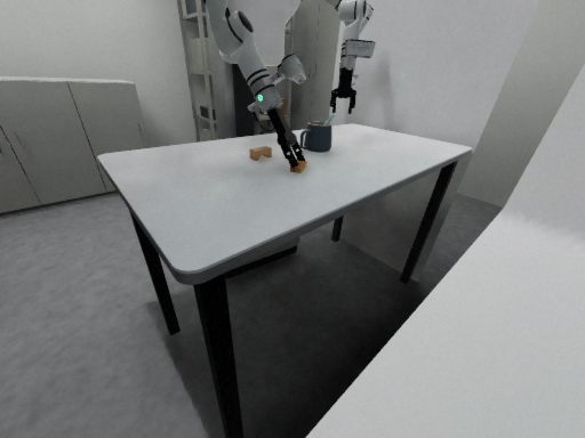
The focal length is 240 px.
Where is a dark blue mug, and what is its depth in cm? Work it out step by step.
Location: (314, 143)
Opposite edges: (300, 134), (332, 138)
Apparent size = sqrt((332 - 300)**2 + (138 - 134)**2) = 32 px
Physical size ~ 10.6 cm
Depth = focal length * physical size / apparent size = 240 * 10.6 / 32 = 79.5 cm
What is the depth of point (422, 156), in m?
0.823
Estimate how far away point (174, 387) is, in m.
0.855
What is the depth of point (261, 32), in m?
0.836
